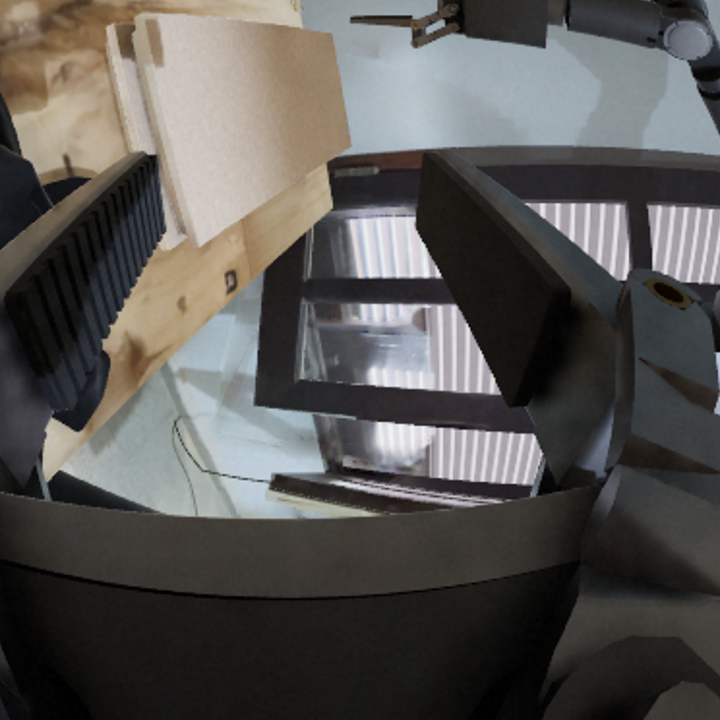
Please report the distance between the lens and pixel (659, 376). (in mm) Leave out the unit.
31
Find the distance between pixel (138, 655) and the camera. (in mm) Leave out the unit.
17
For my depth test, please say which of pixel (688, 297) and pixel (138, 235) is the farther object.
pixel (138, 235)
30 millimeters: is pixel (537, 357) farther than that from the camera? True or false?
true
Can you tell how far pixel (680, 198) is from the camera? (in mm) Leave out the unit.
614
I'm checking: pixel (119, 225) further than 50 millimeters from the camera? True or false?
true
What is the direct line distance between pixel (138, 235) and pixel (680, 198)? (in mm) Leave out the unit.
855
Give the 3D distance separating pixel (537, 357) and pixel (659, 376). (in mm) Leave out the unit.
25
